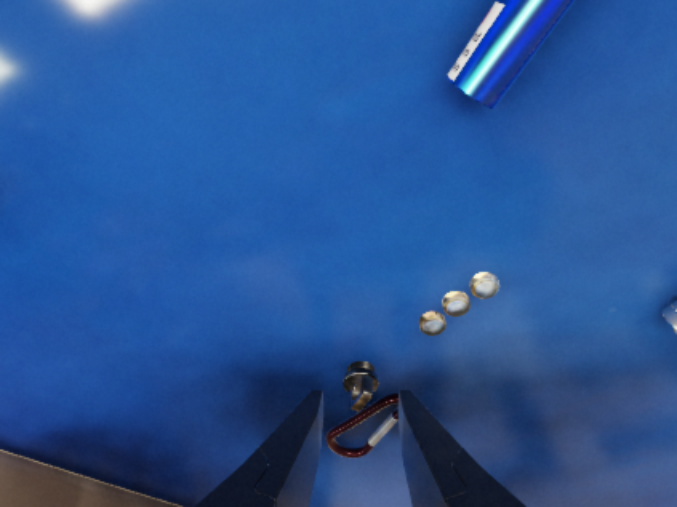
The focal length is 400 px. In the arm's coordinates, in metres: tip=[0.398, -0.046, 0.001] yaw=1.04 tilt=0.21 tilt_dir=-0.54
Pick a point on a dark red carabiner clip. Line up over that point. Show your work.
Dark red carabiner clip: pixel (372, 407)
Where the gripper would land: (361, 386)
Gap right in the picture ≈ 0.005 m
Gap up in the picture ≈ -0.018 m
Picture right, in the arm's axes = (cos(yaw), sin(yaw)) = (cos(1.04), sin(1.04)) = (0.506, 0.862)
Picture up, in the arm's axes = (-sin(yaw), cos(yaw)) = (-0.862, 0.506)
Move = gap right × picture right + gap up × picture up = 0.005 × (0.506, 0.862) + (-0.018) × (-0.862, 0.506) = (0.018, -0.005) m
Goal = tip + move = (0.398, -0.046) + (0.018, -0.005) = (0.416, -0.051) m
Distance to move = √(0.018² + (-0.005)²) = 0.019 m
Lined up before the move (within 0.02 m)? 0.019 < 0.02, so yes
